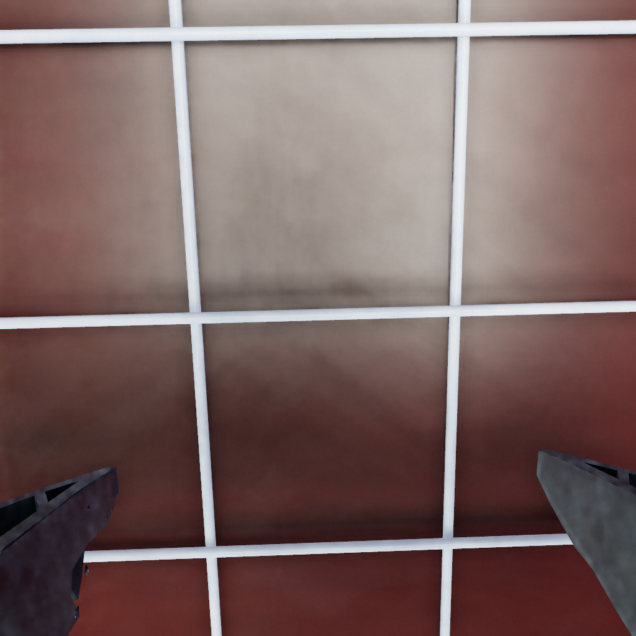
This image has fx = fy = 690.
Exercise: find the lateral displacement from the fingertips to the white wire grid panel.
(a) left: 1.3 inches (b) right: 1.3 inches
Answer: (a)
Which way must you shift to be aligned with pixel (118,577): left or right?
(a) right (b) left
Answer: (b)
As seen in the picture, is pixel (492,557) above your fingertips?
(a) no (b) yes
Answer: (a)
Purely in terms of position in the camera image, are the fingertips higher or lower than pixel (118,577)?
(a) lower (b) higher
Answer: (b)
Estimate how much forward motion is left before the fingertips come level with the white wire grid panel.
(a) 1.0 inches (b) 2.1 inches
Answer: (a)
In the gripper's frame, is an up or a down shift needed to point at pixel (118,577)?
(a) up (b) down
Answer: (b)
